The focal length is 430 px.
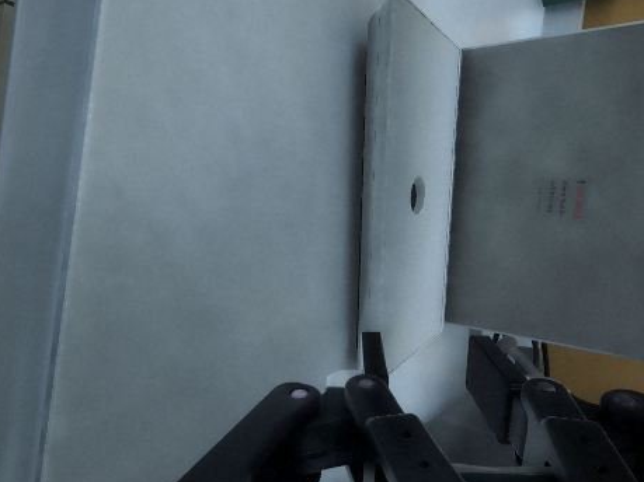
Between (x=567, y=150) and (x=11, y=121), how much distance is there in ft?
0.825

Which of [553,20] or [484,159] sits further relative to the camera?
[553,20]

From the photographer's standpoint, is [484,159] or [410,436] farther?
[484,159]

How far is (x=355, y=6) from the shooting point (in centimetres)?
20.1

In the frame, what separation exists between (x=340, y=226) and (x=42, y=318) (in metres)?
0.129

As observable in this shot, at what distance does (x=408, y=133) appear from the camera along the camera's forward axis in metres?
0.208

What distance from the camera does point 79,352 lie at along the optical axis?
106mm

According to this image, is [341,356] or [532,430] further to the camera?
[341,356]

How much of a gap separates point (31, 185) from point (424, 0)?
0.796 feet

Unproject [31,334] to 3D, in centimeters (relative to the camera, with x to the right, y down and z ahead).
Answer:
(-7.3, 2.4, 10.8)

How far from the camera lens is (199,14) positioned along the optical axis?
0.426 ft

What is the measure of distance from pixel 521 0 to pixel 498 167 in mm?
344

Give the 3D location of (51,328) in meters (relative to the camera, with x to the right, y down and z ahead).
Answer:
(-0.065, 0.021, 0.103)

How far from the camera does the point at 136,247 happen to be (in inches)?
4.63

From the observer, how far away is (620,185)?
0.225 meters

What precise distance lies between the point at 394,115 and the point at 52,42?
128mm

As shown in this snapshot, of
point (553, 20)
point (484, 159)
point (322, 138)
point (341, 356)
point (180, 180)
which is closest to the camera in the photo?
point (180, 180)

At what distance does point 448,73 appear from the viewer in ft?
0.808

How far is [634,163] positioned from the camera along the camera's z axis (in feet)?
0.725

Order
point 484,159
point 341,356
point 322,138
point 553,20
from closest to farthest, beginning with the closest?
point 322,138 → point 341,356 → point 484,159 → point 553,20

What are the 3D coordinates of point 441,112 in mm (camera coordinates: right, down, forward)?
(67, -71, 243)

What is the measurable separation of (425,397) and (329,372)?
0.166 m

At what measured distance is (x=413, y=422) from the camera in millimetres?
91
